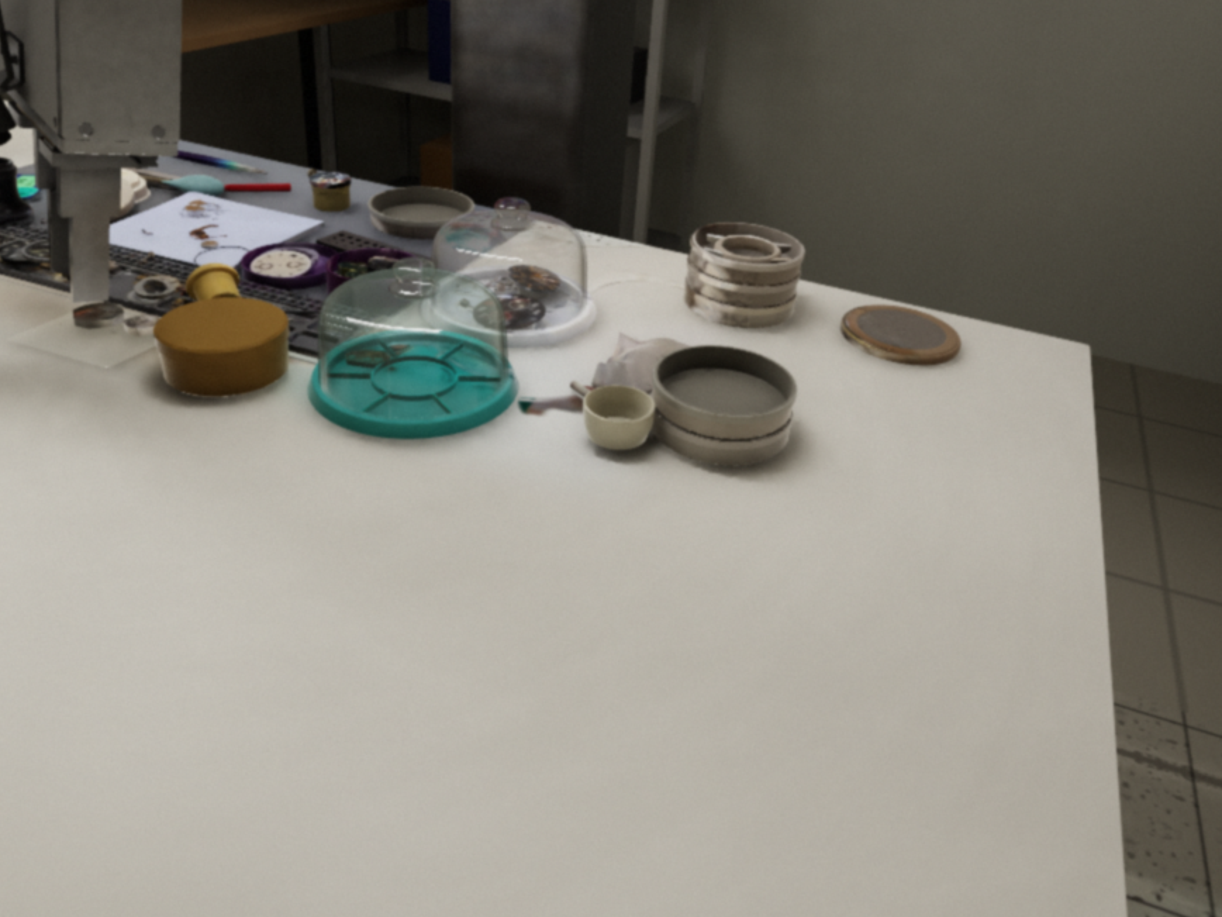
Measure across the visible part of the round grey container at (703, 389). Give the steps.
Actual span ≈ 6.6 cm
Edge pixels: (653, 384), (795, 400)
Apparent span = √((795 - 653)² + (400 - 384)²) = 143 px
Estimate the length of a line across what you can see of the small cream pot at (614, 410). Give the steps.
Actual span ≈ 3.2 cm
Edge pixels: (583, 416), (653, 416)
Apparent span = 653 - 583 = 70 px
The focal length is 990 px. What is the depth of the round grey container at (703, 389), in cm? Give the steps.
Distance from the camera = focal length · actual span / apparent span = 990 · 6.6 / 143 = 45.7 cm
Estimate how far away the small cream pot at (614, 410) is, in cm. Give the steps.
Distance from the camera = focal length · actual span / apparent span = 990 · 3.2 / 70 = 45.3 cm
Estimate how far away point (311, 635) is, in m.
0.333
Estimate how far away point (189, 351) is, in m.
0.441
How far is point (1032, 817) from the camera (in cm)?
29.9
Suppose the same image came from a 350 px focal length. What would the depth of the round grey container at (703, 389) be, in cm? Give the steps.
Distance from the camera = focal length · actual span / apparent span = 350 · 6.6 / 143 = 16.2 cm
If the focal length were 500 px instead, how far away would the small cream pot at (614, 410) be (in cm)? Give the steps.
Distance from the camera = focal length · actual span / apparent span = 500 · 3.2 / 70 = 22.9 cm
